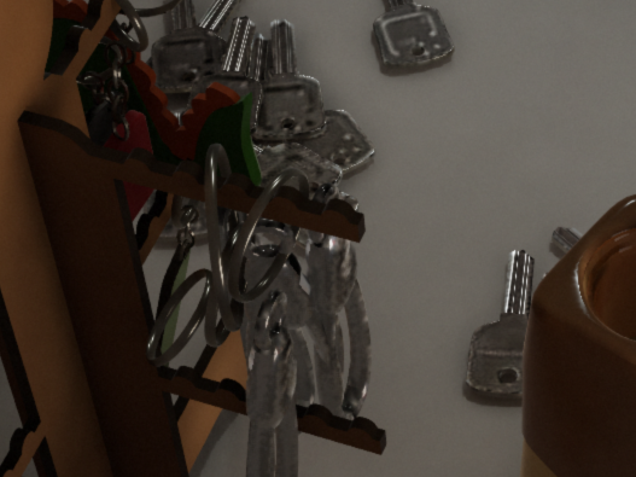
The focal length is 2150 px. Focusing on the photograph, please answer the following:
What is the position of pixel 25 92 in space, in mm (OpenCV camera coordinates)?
(-52, -26, 383)

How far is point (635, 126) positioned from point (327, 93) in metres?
0.087

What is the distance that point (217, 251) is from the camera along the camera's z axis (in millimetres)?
370

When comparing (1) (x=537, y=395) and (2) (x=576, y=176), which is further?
(2) (x=576, y=176)

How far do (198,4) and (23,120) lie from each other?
25.8cm

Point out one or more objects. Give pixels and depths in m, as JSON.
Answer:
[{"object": "piled key", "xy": [292, 87], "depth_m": 0.603}, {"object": "red keychain", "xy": [121, 133], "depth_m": 0.433}, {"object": "silver keychains", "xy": [255, 277], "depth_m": 0.395}, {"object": "single square head key", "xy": [402, 38], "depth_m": 0.616}]

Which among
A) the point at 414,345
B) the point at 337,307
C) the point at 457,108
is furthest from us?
the point at 457,108

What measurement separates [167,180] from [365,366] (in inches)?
3.23

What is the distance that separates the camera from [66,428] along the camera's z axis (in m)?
0.437

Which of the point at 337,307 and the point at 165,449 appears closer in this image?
the point at 337,307

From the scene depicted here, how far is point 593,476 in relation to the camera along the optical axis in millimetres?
449

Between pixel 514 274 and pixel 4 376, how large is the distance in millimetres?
134

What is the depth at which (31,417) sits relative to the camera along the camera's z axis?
0.424 metres

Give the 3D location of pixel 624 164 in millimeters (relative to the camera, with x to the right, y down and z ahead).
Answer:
(83, -20, 581)

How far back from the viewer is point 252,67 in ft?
2.013

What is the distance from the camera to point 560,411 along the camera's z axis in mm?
441

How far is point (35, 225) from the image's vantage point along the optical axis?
0.400 m

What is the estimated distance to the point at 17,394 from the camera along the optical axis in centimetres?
45.7
